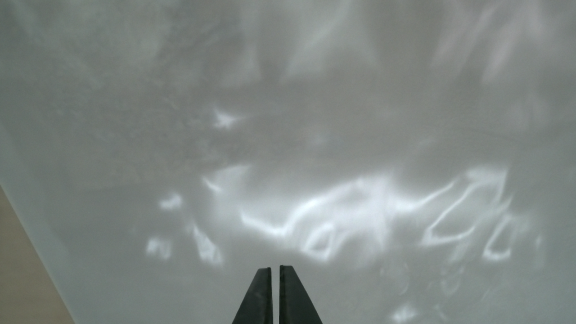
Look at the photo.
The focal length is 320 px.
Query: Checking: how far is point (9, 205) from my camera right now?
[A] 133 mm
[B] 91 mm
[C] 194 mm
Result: A
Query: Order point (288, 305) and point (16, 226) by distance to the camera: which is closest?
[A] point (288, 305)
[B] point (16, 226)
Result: A
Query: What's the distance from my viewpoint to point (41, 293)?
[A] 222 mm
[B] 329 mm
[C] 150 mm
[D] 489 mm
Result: C
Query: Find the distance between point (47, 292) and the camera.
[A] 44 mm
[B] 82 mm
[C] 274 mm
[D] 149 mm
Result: D
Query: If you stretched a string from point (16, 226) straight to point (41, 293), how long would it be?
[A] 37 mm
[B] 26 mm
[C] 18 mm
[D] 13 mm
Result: A
